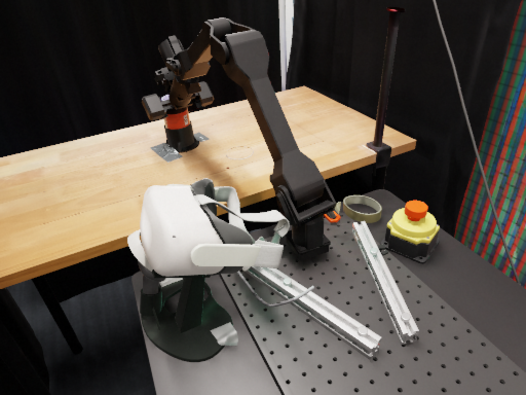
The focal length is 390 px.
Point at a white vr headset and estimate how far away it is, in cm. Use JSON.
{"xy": [192, 248], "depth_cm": 49.6}
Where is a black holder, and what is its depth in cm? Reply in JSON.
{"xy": [180, 144], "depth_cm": 112.0}
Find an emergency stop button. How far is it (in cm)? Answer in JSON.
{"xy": [412, 220], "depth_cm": 71.8}
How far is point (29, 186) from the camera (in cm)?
101.5
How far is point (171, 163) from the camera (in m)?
1.075
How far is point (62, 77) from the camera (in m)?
1.370
